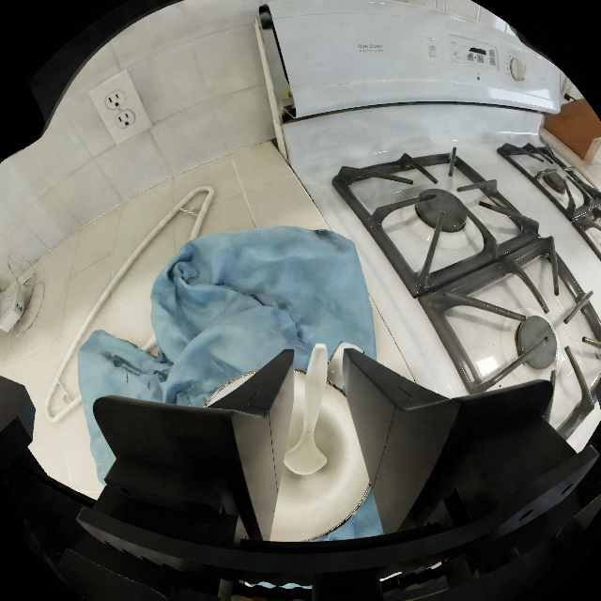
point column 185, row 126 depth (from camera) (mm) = 341
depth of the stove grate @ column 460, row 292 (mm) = 253
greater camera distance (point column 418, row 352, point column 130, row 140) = point column 130, row 140
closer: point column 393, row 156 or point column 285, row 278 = point column 285, row 278
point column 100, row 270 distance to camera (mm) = 323
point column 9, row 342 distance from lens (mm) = 288
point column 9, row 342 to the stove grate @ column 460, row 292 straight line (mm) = 755
